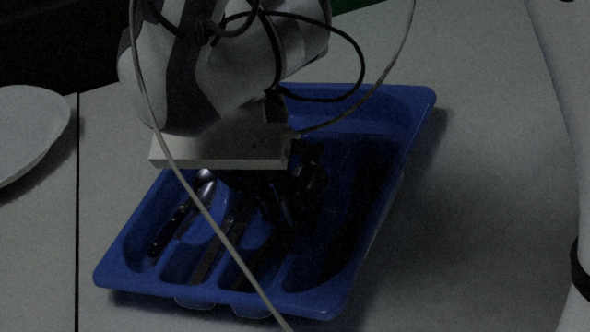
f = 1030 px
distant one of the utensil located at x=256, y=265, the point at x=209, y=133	The utensil located at x=256, y=265
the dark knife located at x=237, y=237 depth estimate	111.4 centimetres
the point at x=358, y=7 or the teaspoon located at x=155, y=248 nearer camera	The teaspoon located at x=155, y=248
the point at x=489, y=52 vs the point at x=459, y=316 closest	The point at x=459, y=316
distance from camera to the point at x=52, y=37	245.6 centimetres
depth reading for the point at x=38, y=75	251.2 centimetres
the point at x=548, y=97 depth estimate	118.4 centimetres
